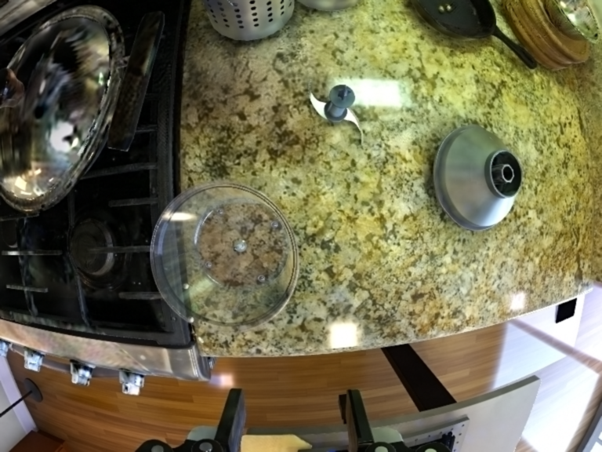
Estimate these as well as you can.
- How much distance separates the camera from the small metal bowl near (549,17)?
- Estimated at 0.250 m.
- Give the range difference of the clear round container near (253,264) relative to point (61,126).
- Approximately 0.132 m.
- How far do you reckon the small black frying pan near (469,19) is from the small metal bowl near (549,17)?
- Roughly 0.152 m.
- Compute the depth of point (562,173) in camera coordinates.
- Roughly 0.352 m from the viewpoint.
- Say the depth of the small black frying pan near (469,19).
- I'd say 0.325 m.
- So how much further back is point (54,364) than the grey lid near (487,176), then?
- Looks like 0.167 m.
